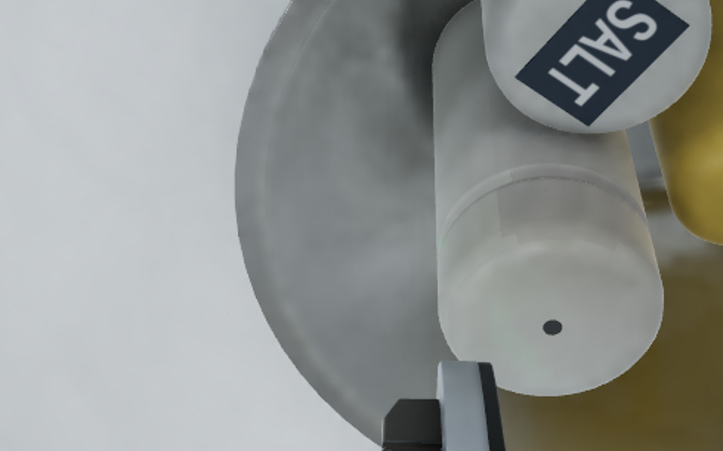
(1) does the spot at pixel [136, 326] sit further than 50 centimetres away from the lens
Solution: no
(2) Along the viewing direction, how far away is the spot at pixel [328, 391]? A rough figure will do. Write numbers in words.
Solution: twenty-four centimetres
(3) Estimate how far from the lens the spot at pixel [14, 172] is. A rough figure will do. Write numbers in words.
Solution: thirty-one centimetres
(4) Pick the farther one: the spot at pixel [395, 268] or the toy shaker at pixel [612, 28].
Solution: the spot at pixel [395, 268]
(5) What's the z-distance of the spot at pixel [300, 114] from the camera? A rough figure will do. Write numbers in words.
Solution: twenty-three centimetres
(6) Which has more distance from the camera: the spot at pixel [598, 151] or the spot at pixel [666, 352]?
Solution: the spot at pixel [666, 352]
